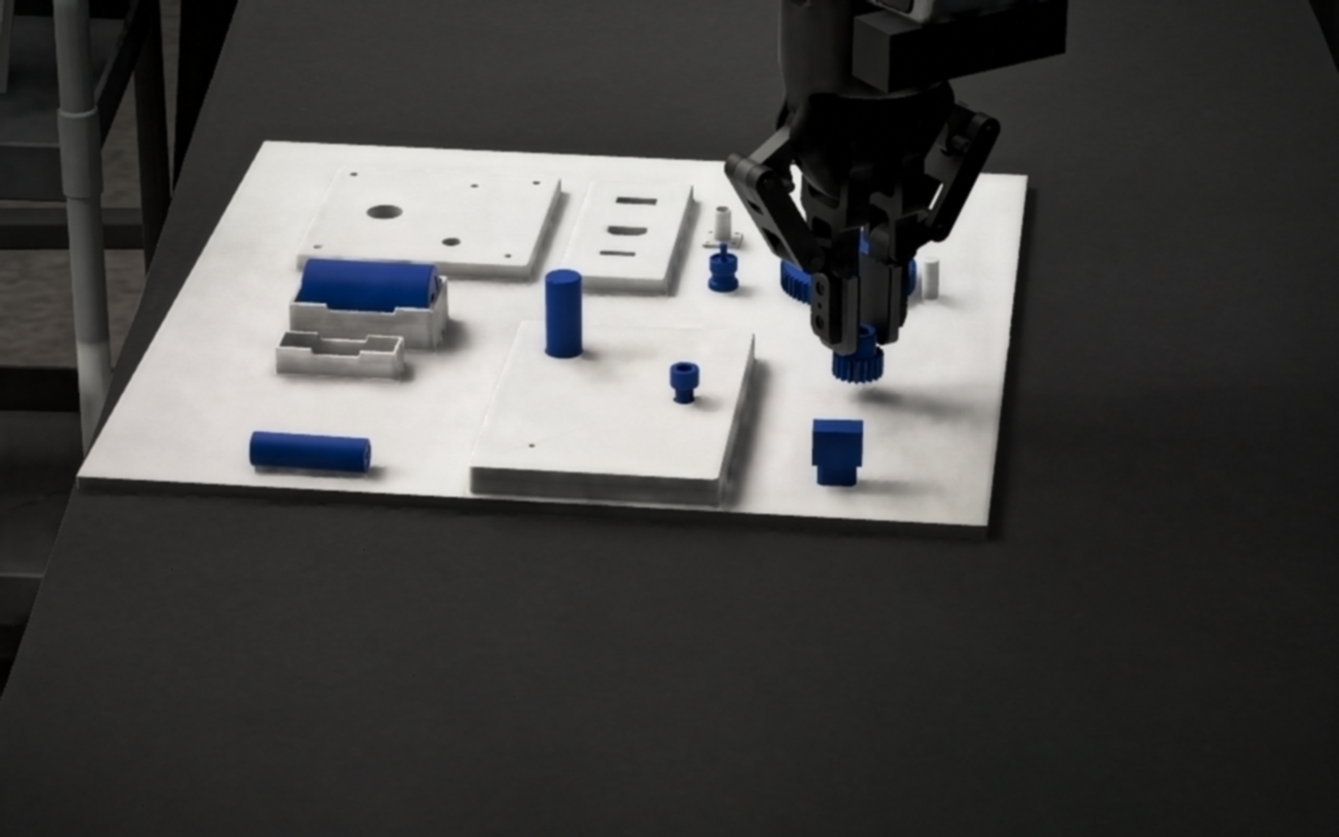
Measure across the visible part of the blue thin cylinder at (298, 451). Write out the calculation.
Actual size ≈ 5.1 cm
Edges: (249, 448), (371, 456)
Size in pixels = √((371 - 249)² + (456 - 448)²) = 122 px
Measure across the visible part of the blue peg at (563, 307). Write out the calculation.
Actual size ≈ 3.9 cm
Edges: (563, 269), (563, 358)
Size in pixels = 358 - 269 = 89 px
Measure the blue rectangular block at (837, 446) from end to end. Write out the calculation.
Actual size ≈ 2.8 cm
Edges: (837, 420), (837, 486)
Size in pixels = 486 - 420 = 66 px
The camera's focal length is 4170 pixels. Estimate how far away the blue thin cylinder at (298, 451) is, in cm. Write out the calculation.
Distance from the camera = focal length · actual size / size in pixels = 4170 · 5.1 / 122 = 174.3 cm
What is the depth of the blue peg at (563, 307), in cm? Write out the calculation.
Distance from the camera = focal length · actual size / size in pixels = 4170 · 3.9 / 89 = 182.7 cm
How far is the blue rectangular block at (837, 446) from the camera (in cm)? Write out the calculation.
Distance from the camera = focal length · actual size / size in pixels = 4170 · 2.8 / 66 = 176.9 cm
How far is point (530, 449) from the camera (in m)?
1.75
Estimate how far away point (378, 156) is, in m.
2.08
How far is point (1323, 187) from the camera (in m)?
2.06
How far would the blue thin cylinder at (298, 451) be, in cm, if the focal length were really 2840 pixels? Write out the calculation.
Distance from the camera = focal length · actual size / size in pixels = 2840 · 5.1 / 122 = 118.7 cm
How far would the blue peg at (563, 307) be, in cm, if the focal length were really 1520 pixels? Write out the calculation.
Distance from the camera = focal length · actual size / size in pixels = 1520 · 3.9 / 89 = 66.6 cm
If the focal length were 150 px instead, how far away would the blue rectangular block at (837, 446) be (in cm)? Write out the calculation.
Distance from the camera = focal length · actual size / size in pixels = 150 · 2.8 / 66 = 6.4 cm
